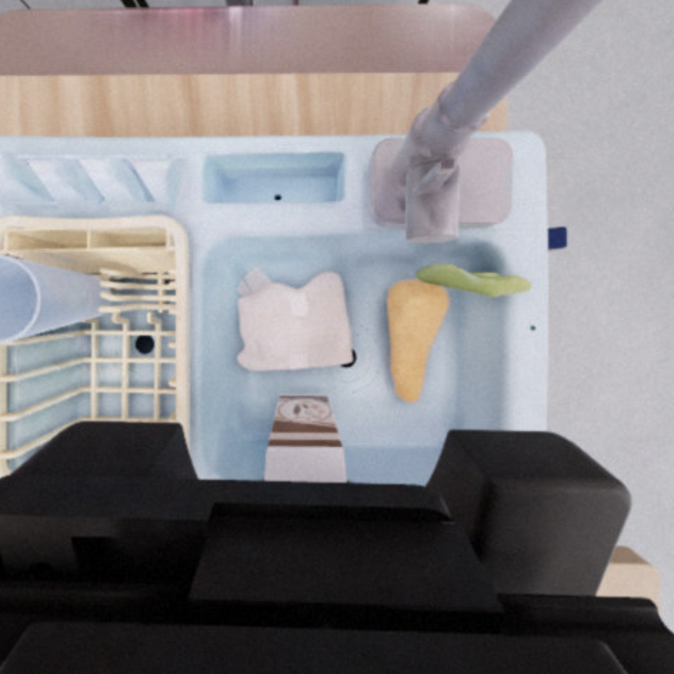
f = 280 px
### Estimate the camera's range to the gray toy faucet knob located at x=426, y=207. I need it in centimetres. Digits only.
12.9

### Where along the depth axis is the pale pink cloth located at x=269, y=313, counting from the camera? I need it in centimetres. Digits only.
21.9

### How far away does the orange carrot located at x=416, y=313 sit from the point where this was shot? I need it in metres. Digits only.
0.208

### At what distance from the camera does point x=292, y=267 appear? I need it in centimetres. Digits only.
22.5

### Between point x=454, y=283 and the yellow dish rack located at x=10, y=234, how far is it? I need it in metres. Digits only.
0.295

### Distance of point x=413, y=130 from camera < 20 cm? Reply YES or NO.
YES.

